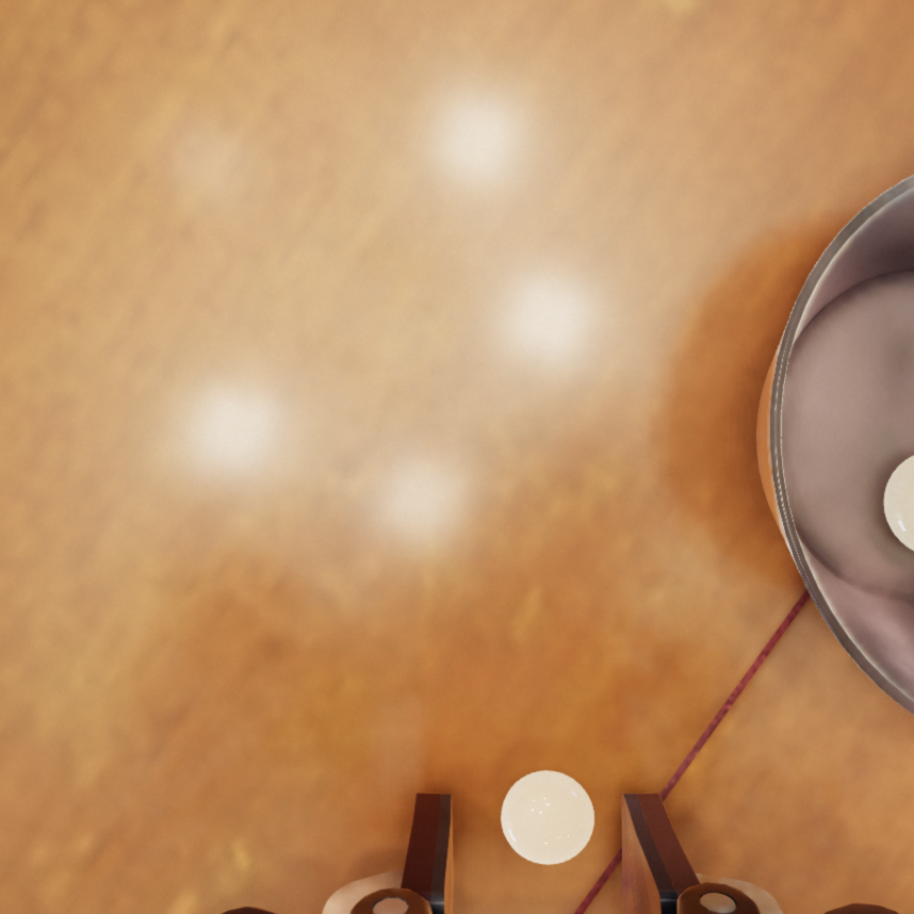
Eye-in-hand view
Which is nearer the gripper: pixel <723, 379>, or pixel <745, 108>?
pixel <723, 379>
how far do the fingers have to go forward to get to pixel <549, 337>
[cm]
0.5
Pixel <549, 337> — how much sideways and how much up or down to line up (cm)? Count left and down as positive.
[-0.2, -9.7]
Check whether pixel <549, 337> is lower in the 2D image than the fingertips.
no
